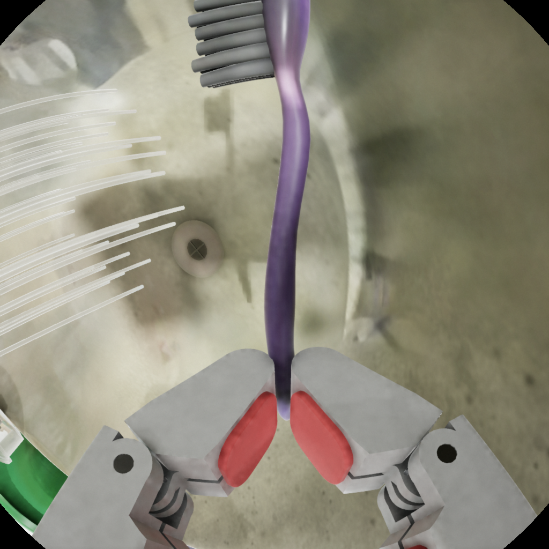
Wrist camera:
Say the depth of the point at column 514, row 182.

2.0 in

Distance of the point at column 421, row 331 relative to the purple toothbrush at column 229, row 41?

6.2 in

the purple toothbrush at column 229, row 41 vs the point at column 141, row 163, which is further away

the point at column 141, row 163

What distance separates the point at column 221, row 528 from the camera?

6.1 in

